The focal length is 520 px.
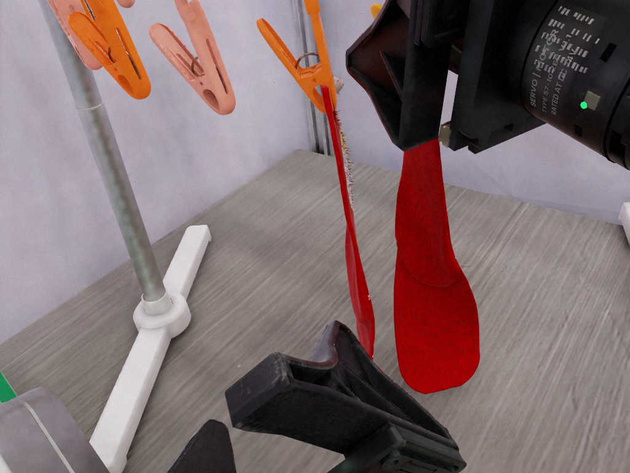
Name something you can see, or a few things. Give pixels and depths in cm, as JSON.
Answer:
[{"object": "pink round clip hanger", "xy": [128, 66], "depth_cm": 30.6}, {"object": "red sock", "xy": [361, 307], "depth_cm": 34.1}]

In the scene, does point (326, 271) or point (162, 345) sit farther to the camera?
point (326, 271)

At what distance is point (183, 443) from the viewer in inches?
18.53

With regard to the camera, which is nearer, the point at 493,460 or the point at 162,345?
the point at 493,460

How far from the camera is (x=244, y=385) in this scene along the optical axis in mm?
146

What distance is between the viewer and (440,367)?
43.7 cm

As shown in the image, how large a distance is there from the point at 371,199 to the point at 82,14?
1.691 feet

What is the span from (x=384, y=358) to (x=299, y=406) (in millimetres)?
391

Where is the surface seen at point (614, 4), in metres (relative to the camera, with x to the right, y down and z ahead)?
(0.092, -0.072, 0.161)

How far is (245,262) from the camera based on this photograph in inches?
26.84

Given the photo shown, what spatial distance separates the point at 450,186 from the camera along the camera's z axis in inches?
30.47

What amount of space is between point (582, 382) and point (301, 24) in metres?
0.66

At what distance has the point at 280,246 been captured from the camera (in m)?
0.70

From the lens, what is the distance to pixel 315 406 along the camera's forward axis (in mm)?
150

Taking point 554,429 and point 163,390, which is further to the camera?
point 163,390

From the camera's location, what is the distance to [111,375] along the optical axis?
0.55 m

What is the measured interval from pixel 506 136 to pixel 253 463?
347 mm

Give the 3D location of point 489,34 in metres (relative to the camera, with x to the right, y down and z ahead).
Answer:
(0.061, -0.070, 0.183)
